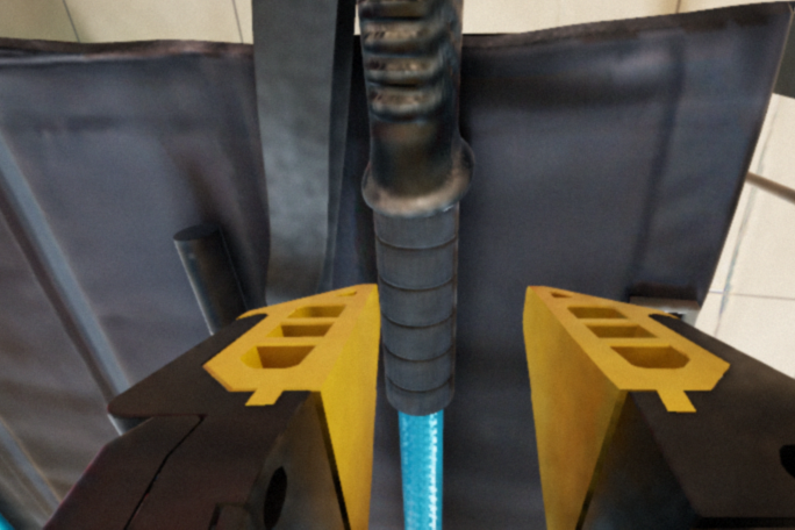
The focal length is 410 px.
| the spot at pixel <248, 152> above/below tool axis (wrist cam) | 3.3 centimeters up |
| gripper move toward the spot at pixel <69, 80> | 13.0 centimeters to the left, 5.4 centimeters up and 5.6 centimeters forward |
| the spot at pixel <248, 152> L-R distance from jaws | 6.9 centimeters to the left |
| the spot at pixel <115, 127> vertical offset from gripper line, tool frame | 3.9 centimeters up |
| axial distance tip to the spot at pixel <248, 152> | 4.4 centimeters |
